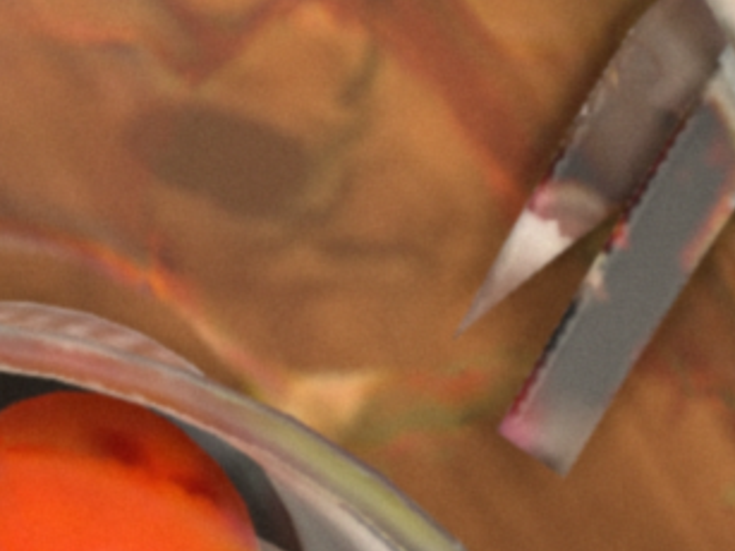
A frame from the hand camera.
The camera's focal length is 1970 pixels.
- what depth is the spot at 415,231 at
[A] 101.6 cm [B] 48.7 cm [C] 211.7 cm [D] 23.4 cm
- D
- what depth is the small orange ball at 116,501 at
[A] 16.1 cm [B] 32.6 cm
- A
- what depth is the spot at 17,85 at
[A] 34.8 cm [B] 22.4 cm
- B
- what depth is the spot at 515,542 at
[A] 7.3 cm [B] 24.4 cm [C] 13.3 cm
- B
- what depth is the spot at 551,303 at
[A] 11.7 cm [B] 23.8 cm [C] 16.7 cm [D] 8.2 cm
- B
- what depth is the spot at 163,298 at
[A] 14.8 cm [B] 36.3 cm [C] 9.4 cm [D] 23.2 cm
- D
